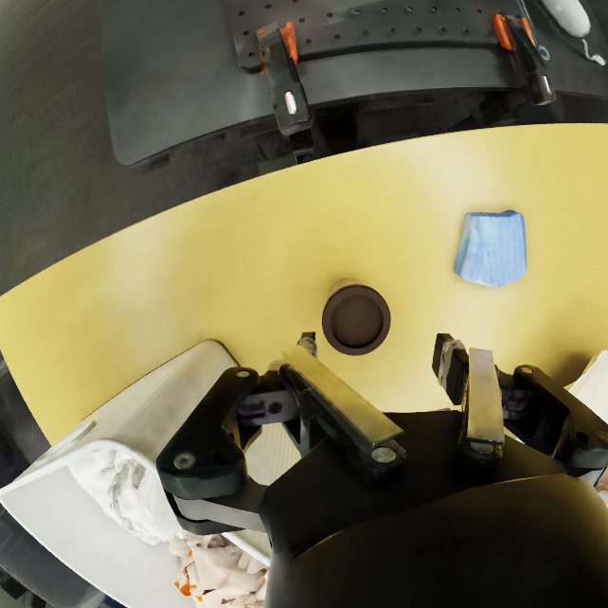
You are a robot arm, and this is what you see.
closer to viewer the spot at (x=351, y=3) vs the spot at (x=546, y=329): spot at (x=351, y=3)
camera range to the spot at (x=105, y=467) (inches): 9.4
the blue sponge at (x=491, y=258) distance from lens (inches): 9.1
